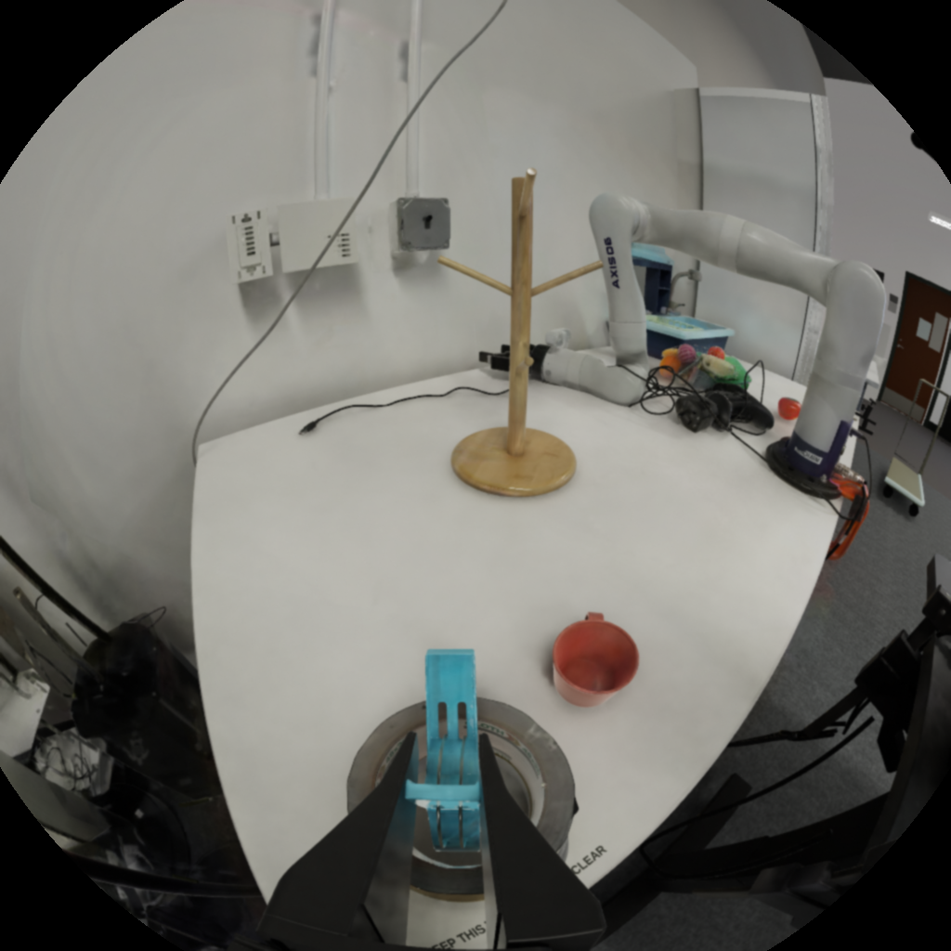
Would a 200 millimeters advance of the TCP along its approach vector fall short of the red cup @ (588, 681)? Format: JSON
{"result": false}
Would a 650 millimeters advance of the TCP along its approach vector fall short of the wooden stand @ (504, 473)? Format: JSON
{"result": false}
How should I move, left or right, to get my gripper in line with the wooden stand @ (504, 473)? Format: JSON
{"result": "right"}
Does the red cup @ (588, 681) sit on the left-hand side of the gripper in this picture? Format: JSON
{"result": false}
